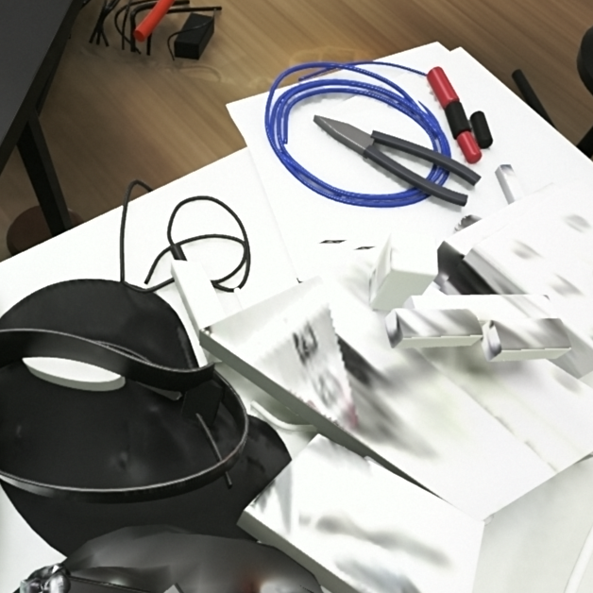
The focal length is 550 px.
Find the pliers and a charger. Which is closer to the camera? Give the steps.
Pliers: pixel (344, 137), depth ~ 62.8 cm
Charger: pixel (200, 303), depth ~ 50.4 cm
Depths: 50.4 < 62.8
Closer to the camera: charger
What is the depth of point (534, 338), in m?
0.388
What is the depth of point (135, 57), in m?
1.633
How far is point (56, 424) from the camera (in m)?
0.471
